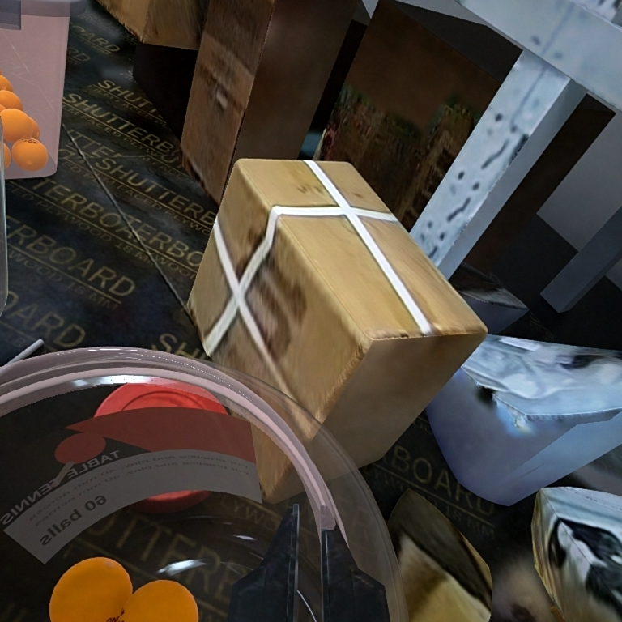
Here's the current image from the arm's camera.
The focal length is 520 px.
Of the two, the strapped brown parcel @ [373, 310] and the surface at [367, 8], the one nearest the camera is the strapped brown parcel @ [373, 310].
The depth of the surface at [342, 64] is 1062 millimetres.
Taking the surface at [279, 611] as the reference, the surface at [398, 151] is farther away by 532 millimetres.
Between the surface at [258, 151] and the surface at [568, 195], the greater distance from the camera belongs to the surface at [568, 195].
